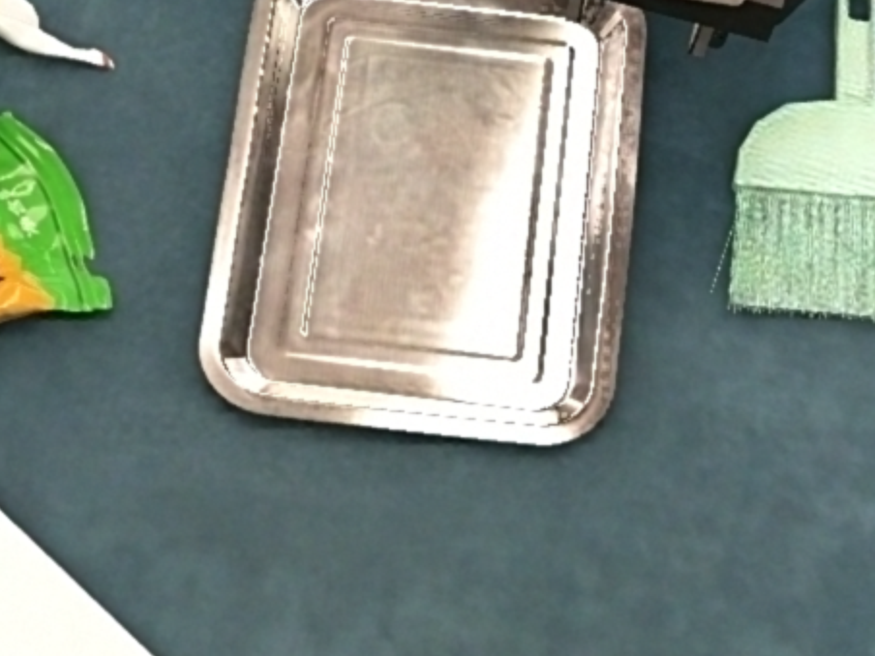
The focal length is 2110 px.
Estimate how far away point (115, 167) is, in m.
0.968
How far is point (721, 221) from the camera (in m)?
0.973
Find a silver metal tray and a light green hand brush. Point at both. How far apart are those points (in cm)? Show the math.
Silver metal tray: at (401, 126), depth ≈ 98.0 cm
Light green hand brush: at (810, 192), depth ≈ 97.3 cm
Offset across the image ≈ 19.1 cm
Depth offset = 98.0 - 97.3 = 0.7 cm
Total distance = √(offset across the image² + depth offset²) = √(19.1² + 0.7²) = 19.1 cm
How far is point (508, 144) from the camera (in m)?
0.980
